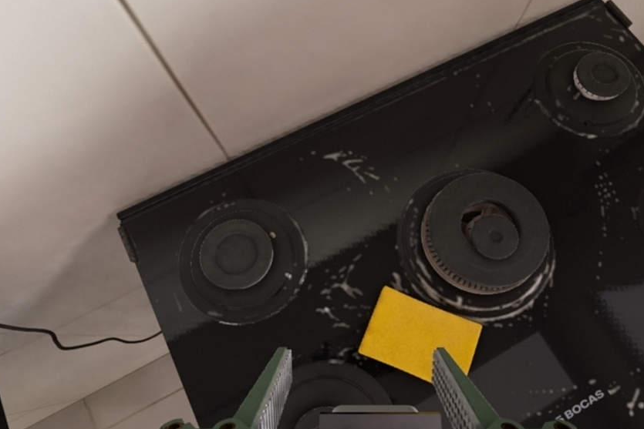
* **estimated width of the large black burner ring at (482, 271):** 14 centimetres
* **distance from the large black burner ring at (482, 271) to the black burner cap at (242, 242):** 28 centimetres
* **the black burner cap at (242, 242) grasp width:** 8 centimetres
